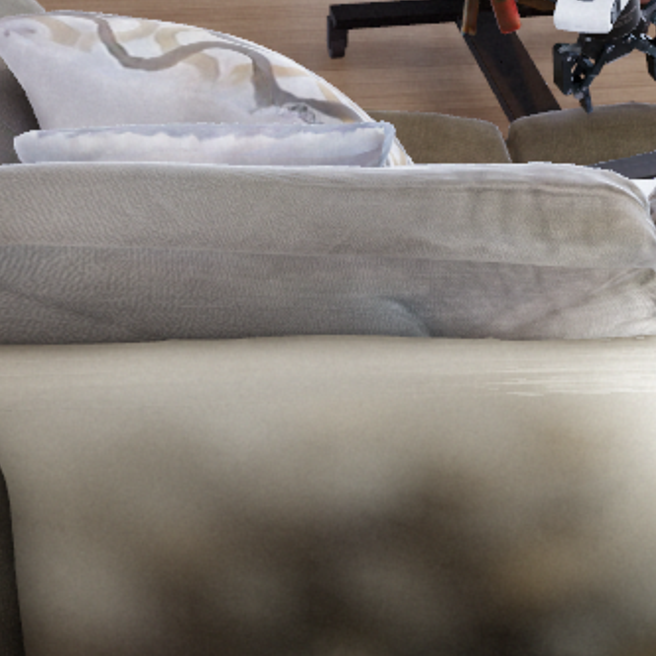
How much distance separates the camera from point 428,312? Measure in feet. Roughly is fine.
6 feet.
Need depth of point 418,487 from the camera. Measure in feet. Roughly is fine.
6 feet.
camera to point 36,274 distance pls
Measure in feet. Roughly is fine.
5 feet.
